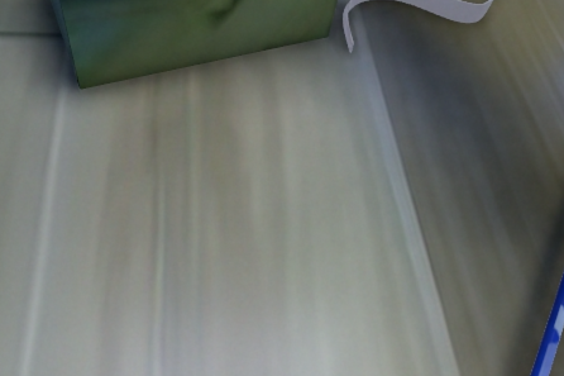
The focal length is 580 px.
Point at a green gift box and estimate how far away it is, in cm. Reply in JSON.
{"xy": [252, 18], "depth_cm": 32.2}
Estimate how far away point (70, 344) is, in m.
0.229
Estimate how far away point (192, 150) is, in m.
0.296
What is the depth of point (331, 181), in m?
0.301
